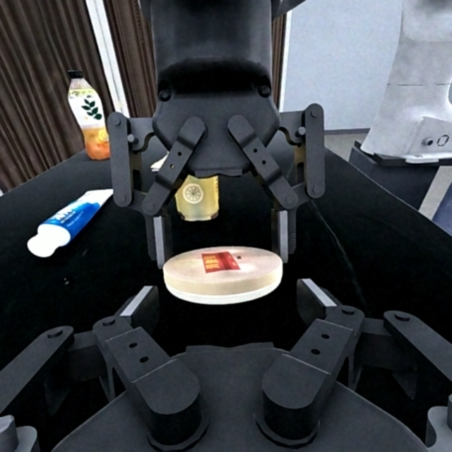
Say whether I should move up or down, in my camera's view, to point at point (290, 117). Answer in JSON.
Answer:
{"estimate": "up"}
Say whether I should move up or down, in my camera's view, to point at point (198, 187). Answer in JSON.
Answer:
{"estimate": "up"}
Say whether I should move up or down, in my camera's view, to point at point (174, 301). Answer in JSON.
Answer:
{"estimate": "down"}
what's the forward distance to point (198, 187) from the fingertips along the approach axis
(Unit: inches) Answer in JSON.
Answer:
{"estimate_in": 6.7}
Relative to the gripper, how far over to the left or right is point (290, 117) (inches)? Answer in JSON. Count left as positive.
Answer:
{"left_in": -1.7}
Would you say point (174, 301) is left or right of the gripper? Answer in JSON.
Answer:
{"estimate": "left"}
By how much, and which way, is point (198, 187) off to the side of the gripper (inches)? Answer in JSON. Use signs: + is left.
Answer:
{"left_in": 1.4}
